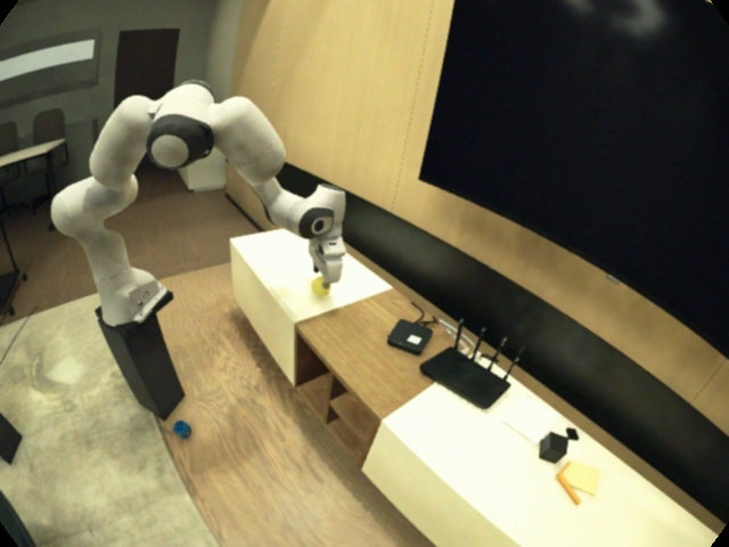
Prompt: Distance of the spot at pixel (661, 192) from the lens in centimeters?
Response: 37.5

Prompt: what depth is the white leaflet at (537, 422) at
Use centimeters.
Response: 61.8

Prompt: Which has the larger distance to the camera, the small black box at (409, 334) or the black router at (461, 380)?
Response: small black box

